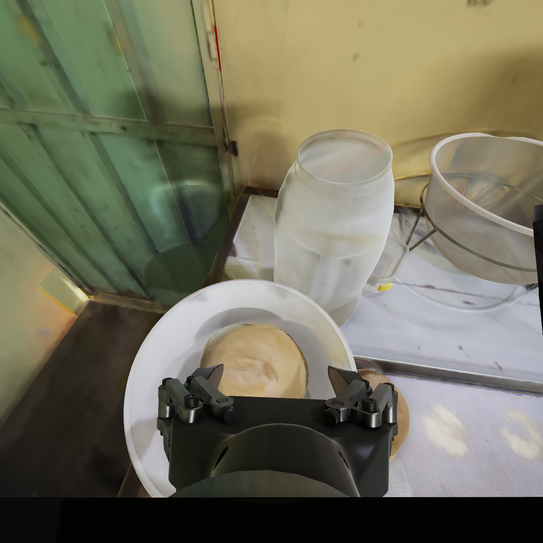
**Question:** what depth is the dark wire bowl stand at (424,211) at
In inches, please. A rough figure will do. Spell it out.
**Answer:** Twenty inches

**Question:** Judging from the image, how far is the dark wire bowl stand at (424,211) from the translucent white plastic jug at (341,189)? In inches, please. A rough figure will do. Spell it out.
**Answer:** Thirteen inches

**Question:** For this image, determine the depth of the translucent white plastic jug at (341,189). In inches, please. A rough figure will do. Spell it out.
**Answer:** Ten inches

**Question:** Tell which is farther away: point (404,67) or point (164,448).
**Answer:** Point (404,67)

**Question:** How far is point (404,67) to point (164,448)? In inches, please. A rough figure will do. Spell it out.
**Answer:** Twenty-five inches

**Question:** Camera-to-point (290,462) range? In inches, please. A rough figure will do. Spell it out.
**Answer:** Three inches

**Question:** If you stretched a string from point (162,464) straight to point (290,462), how long would it be? In inches, please. A rough figure will do. Spell it out.
**Answer:** Nine inches

**Question:** depth of point (30,215) relative to point (162,464), how much more
In inches, please. A rough figure will do. Spell it out.
**Answer:** Thirty-four inches

